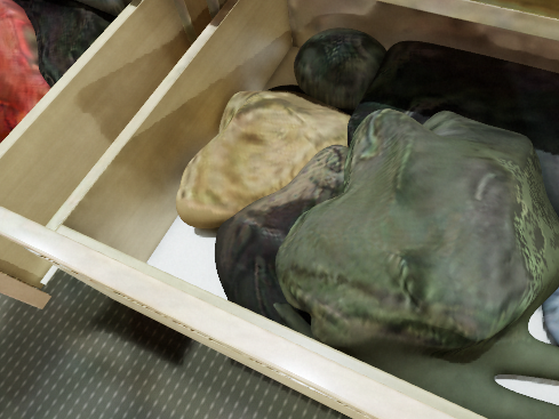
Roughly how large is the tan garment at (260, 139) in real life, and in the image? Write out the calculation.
Real span ≈ 21.0 cm
Edge pixels: (177, 193), (320, 101)
Span in the image = √((320 − 177)² + (193 − 101)²) = 170 px
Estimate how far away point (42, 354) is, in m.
1.020
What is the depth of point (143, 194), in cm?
43.1
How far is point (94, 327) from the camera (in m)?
1.041
